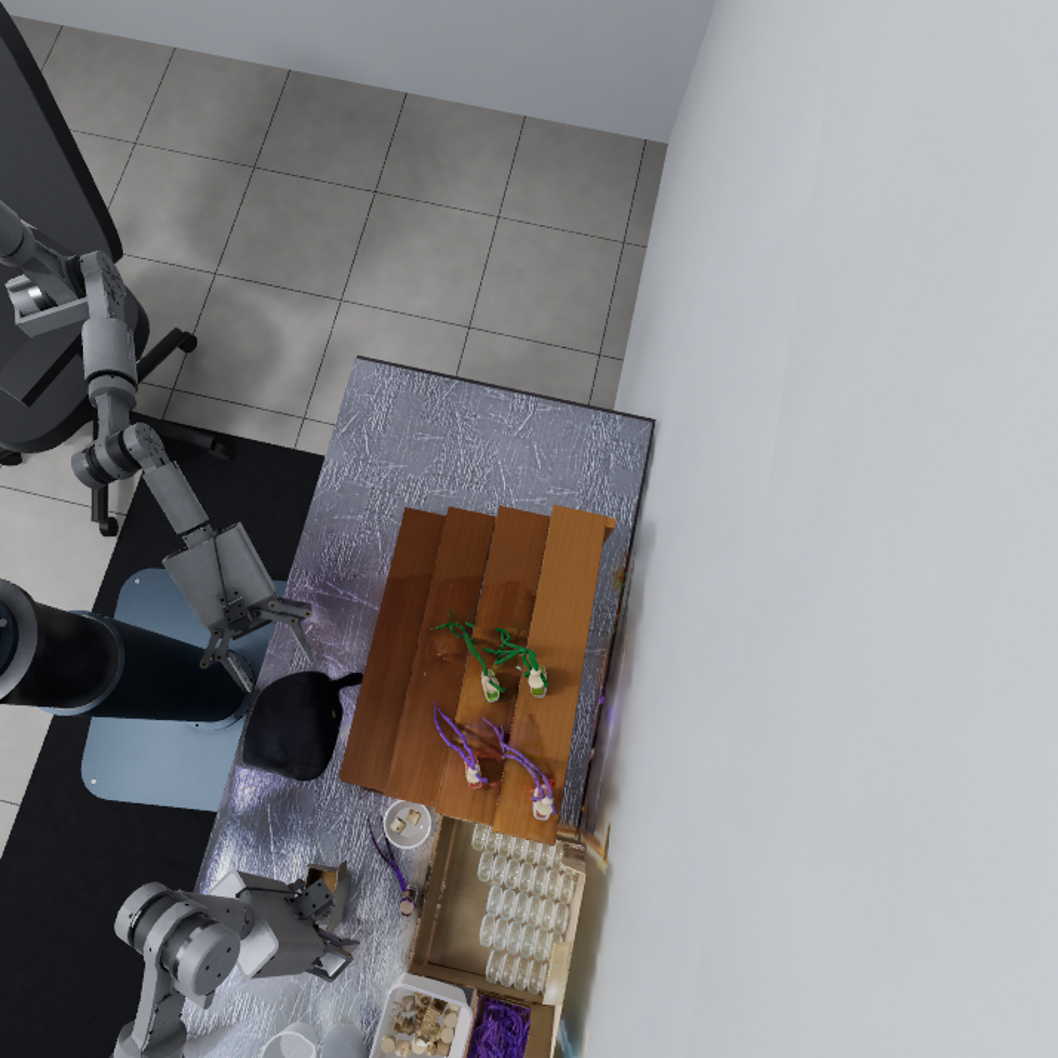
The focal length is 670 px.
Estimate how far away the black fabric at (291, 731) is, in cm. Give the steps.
Physical size ~ 16.4 cm
Edges: (275, 774), (316, 671)
Size in the image = sqrt((316 - 275)**2 + (774 - 671)**2) = 111 px
Depth = focal length * physical size / size in the image = 670 * 16.4 / 111 = 99.0 cm
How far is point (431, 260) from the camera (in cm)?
206.4
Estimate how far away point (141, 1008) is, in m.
0.51
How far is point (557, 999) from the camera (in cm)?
70.9
